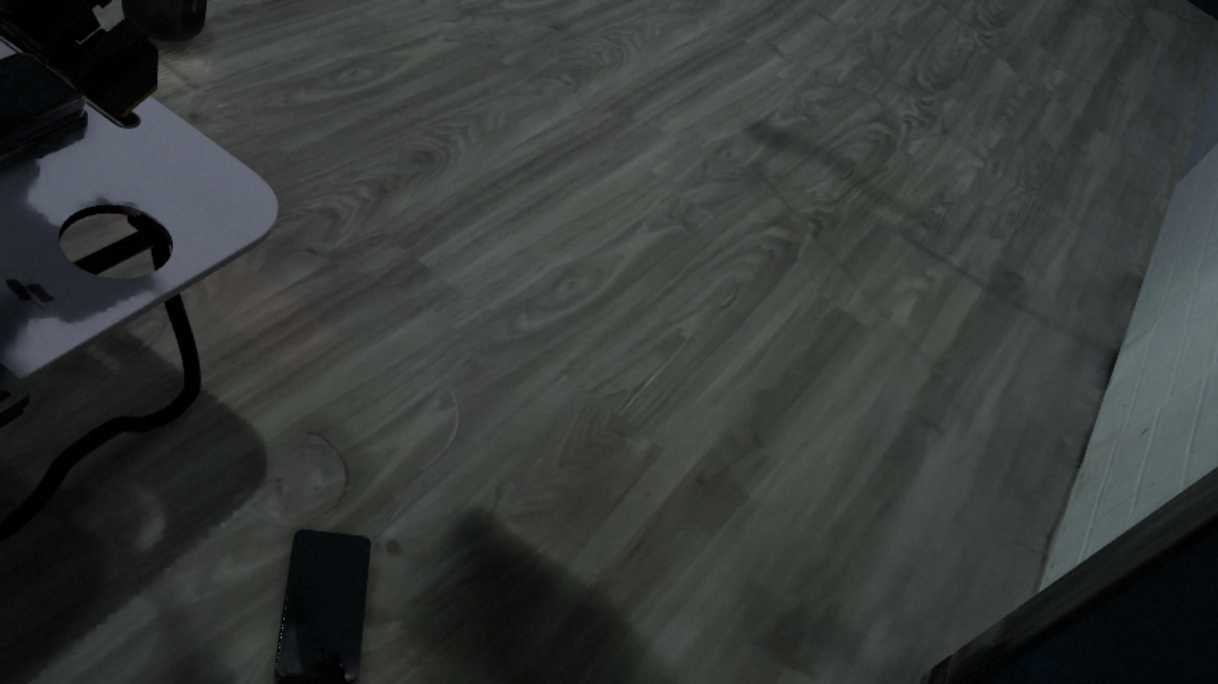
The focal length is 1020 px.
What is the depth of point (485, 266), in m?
1.322
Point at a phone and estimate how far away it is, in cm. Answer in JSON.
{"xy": [317, 578], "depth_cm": 96.3}
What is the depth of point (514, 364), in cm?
123.5
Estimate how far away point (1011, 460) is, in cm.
146.2
